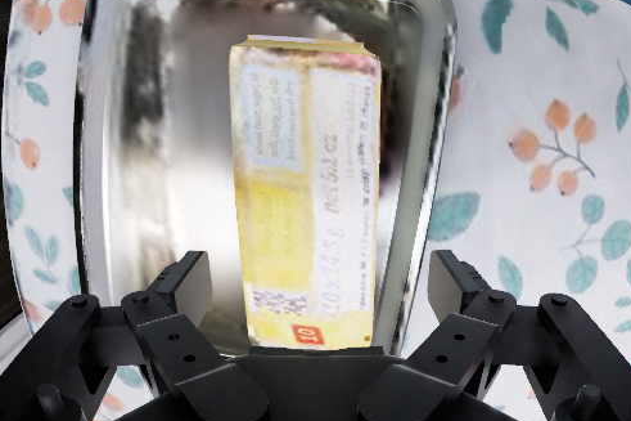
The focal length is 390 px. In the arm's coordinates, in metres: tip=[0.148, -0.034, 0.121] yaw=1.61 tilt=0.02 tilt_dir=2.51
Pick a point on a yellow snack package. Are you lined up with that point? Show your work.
Yellow snack package: at (320, 282)
Where the gripper would land: (319, 232)
Error right in the image ≈ 0.001 m
Error up in the image ≈ -0.029 m
Image right, in the arm's axes = (cos(yaw), sin(yaw)) = (cos(1.61), sin(1.61)) = (-0.039, 0.999)
Image up, in the arm's axes = (-sin(yaw), cos(yaw)) = (-0.999, -0.039)
Move = error right × image right + error up × image up = 0.001 × (-0.039, 0.999) + (-0.029) × (-0.999, -0.039) = (0.029, 0.002) m
Goal = tip + move = (0.148, -0.034) + (0.029, 0.002) = (0.177, -0.032) m
Distance to move = √(0.029² + 0.002²) = 0.029 m
Lined up (within 0.02 m)? 0.029 ≥ 0.02, so no
